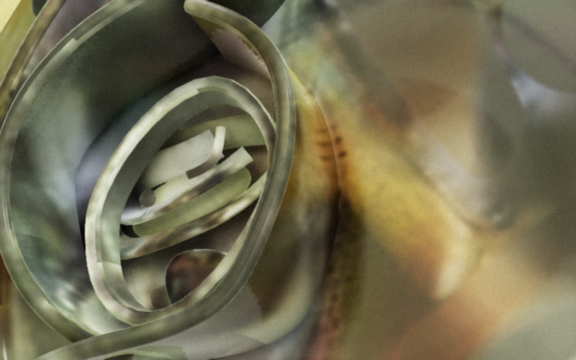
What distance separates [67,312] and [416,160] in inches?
4.44

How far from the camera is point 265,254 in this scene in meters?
0.163

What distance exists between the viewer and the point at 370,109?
0.210 meters

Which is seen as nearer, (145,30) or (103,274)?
(103,274)

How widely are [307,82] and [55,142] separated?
0.291ft

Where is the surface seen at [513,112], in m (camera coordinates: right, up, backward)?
(0.067, 0.020, -0.192)

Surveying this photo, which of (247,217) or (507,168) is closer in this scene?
(507,168)

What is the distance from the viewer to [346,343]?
0.189 metres

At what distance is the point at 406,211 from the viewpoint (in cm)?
19.5

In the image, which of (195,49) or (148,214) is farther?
(195,49)

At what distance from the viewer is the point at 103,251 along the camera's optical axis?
0.198 metres

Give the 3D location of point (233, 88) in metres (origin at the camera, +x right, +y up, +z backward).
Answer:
(-0.016, 0.027, -0.196)

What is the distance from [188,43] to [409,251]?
103 mm

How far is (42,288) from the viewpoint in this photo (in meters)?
0.191

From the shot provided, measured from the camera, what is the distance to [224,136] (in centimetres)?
21.0

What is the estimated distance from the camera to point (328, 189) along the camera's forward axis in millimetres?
198

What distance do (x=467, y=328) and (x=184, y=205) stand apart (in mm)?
96
